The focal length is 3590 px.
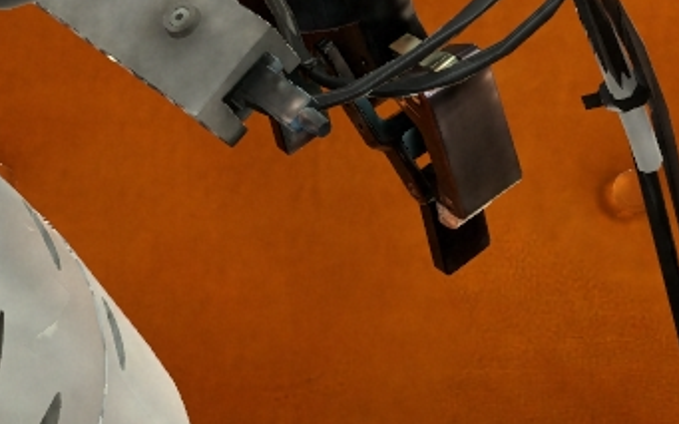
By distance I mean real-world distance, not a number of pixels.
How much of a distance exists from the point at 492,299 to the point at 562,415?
7.2 cm

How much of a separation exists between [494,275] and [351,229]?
0.080 meters

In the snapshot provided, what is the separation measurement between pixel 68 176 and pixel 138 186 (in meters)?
0.038

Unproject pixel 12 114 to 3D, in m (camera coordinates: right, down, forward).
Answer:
(-0.172, -0.051, 1.895)

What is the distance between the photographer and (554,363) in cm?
185.1

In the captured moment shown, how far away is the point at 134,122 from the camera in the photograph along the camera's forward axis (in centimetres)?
188.6

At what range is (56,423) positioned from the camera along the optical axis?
0.727 metres

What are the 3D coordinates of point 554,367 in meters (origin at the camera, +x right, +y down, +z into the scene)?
(0.111, 0.080, 1.852)

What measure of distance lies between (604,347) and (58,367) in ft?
3.736

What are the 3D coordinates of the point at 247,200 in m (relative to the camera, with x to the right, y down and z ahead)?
(-0.048, -0.006, 1.880)

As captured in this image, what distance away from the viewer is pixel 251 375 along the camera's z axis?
6.230ft

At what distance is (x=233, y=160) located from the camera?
1.880 meters

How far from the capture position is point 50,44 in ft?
6.195

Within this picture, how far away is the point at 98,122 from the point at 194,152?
5.3cm

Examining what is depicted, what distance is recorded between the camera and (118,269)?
190.0cm

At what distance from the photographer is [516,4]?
6.024 feet

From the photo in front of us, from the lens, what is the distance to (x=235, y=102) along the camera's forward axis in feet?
3.693

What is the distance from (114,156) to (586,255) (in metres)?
0.255
